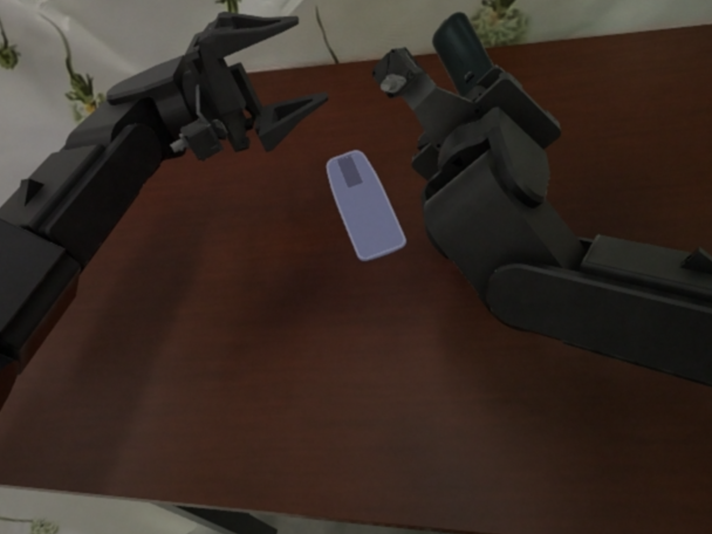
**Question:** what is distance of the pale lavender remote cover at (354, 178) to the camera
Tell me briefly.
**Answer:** Around 25.1 inches.

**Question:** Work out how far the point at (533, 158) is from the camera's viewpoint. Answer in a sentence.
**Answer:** It's roughly 14.5 inches from the lens.

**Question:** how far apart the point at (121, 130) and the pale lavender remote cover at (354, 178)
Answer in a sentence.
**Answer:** My estimate is 10.3 inches.

